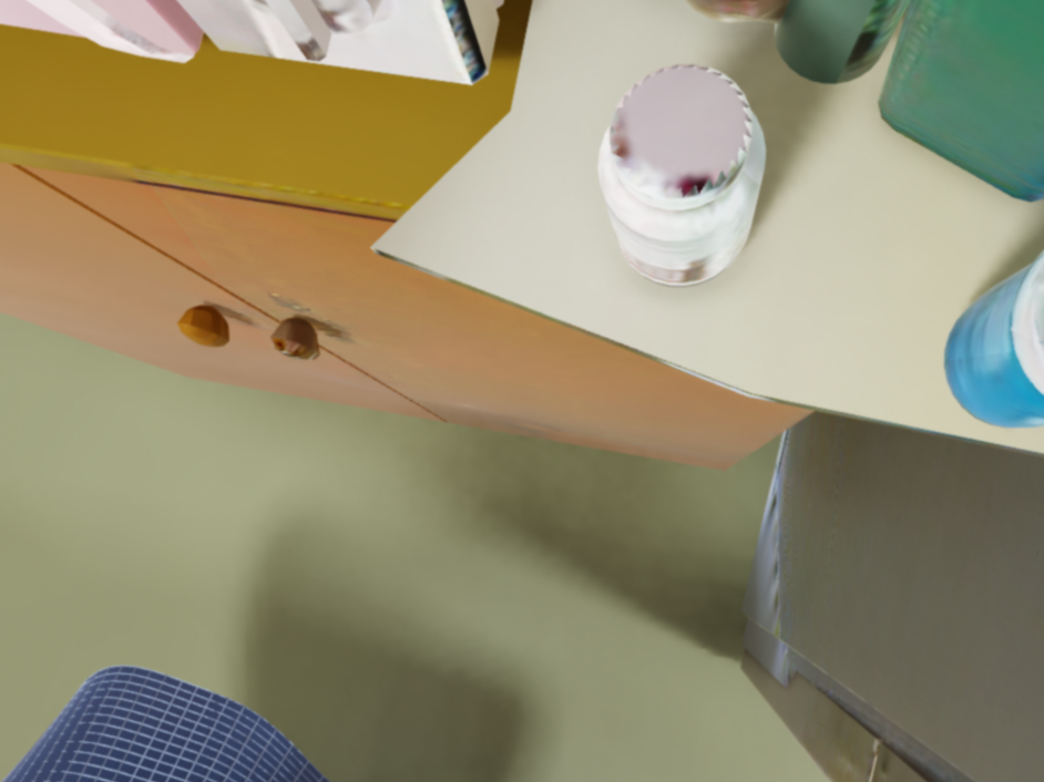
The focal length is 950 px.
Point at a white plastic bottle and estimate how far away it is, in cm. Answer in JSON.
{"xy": [707, 171], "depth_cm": 24.9}
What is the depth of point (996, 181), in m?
0.340
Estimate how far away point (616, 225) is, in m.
0.295
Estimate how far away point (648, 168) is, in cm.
25.0
